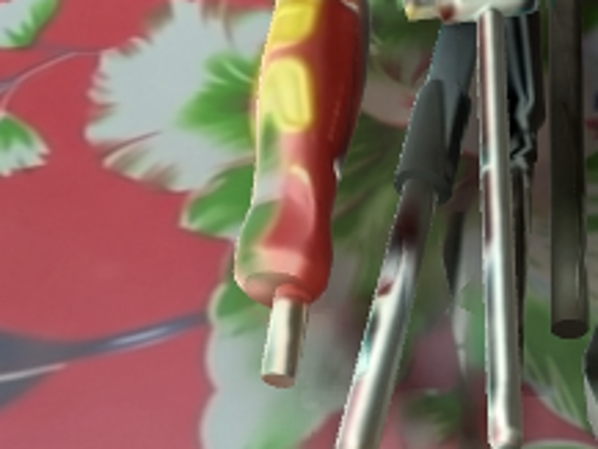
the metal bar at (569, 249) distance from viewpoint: 8 inches.
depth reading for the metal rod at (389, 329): 8 inches.
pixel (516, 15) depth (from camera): 10 inches.
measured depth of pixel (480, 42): 9 inches.
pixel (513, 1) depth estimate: 10 inches.
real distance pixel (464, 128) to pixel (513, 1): 1 inch.
